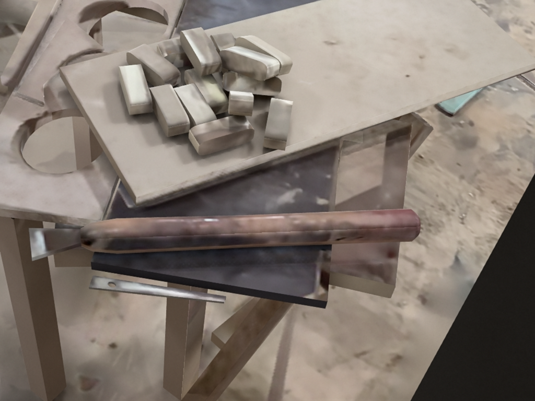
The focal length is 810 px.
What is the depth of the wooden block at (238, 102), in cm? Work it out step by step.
Physical size: about 2.4 cm
Endpoints: (228, 102), (253, 104)
Size in the image = sqrt((253 - 228)^2 + (104 - 102)^2) = 25 px
Distance = focal length * physical size / size in the image = 810 * 2.4 / 25 = 77.8 cm
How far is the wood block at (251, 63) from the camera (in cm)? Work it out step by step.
Physical size: about 6.7 cm
Endpoints: (219, 53), (278, 73)
Size in the image = sqrt((278 - 219)^2 + (73 - 53)^2) = 62 px
Distance = focal length * physical size / size in the image = 810 * 6.7 / 62 = 87.5 cm
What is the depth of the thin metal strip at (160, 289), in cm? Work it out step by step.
Physical size: about 12.3 cm
Endpoints: (90, 282), (226, 297)
Size in the image = sqrt((226 - 90)^2 + (297 - 282)^2) = 137 px
Distance = focal length * physical size / size in the image = 810 * 12.3 / 137 = 72.7 cm
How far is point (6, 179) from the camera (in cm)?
79.2
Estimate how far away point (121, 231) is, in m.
0.714
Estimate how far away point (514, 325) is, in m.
0.619
